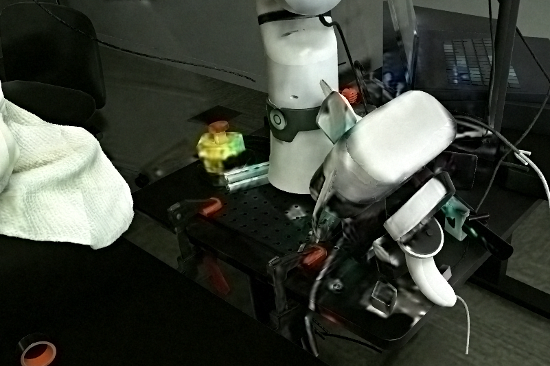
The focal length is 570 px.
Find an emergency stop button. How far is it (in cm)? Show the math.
Pixel: (222, 150)
Edge pixels: (198, 169), (242, 137)
Size in pixels = √((242 - 198)² + (169 - 137)²) = 54 px
Actual size ≈ 10.4 cm
Depth = focal length × actual size / size in pixels = 570 × 10.4 / 54 = 109.8 cm
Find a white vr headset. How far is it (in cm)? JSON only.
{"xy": [390, 149], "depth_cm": 68.0}
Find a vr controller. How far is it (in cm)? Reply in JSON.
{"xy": [417, 233], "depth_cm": 70.3}
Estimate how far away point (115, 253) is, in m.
0.99
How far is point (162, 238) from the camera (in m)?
2.31
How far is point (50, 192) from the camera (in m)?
0.56
